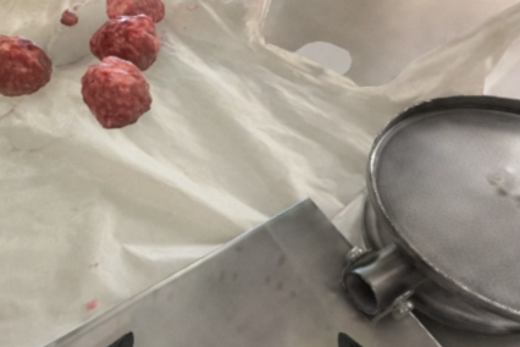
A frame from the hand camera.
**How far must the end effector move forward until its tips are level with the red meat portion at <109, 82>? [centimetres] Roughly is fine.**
20 cm

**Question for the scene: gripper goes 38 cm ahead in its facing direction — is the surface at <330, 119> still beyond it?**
no

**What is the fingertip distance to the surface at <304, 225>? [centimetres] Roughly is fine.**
10 cm

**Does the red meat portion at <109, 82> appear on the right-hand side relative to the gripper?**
no

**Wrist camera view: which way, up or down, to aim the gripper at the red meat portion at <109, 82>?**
up

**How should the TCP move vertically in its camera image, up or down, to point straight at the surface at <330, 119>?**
up

